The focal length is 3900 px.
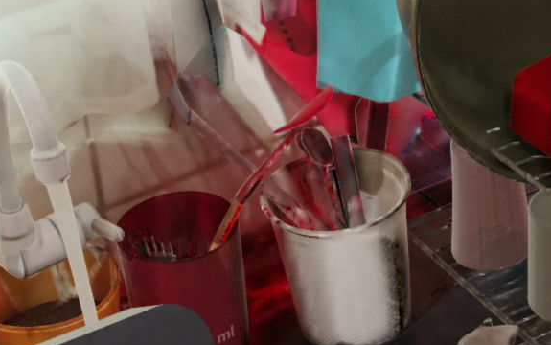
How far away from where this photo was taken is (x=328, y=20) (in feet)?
9.745

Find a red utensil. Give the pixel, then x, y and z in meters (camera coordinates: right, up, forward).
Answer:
[232, 214], at (-0.032, -0.031, 2.895)

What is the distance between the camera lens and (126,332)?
1622 mm

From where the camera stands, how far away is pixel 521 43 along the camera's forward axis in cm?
293.2

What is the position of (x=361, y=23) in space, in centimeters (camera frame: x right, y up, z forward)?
(6.5, 11.3, 295.1)

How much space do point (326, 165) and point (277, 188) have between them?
49mm

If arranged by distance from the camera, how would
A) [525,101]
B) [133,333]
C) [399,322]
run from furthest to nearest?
[399,322] > [525,101] > [133,333]

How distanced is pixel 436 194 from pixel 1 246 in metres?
0.420

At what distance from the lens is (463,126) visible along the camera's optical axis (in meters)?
2.839

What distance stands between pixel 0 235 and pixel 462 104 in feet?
1.160

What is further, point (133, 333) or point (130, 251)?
point (130, 251)

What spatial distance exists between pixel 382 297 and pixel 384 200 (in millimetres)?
84

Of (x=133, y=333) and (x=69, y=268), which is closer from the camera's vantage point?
(x=133, y=333)

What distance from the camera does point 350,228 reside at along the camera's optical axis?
9.585ft

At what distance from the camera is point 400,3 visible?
9.261 ft

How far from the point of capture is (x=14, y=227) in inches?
111.90

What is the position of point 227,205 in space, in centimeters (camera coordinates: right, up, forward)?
(-3.6, -2.5, 294.7)

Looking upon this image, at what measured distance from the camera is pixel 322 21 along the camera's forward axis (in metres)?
2.974
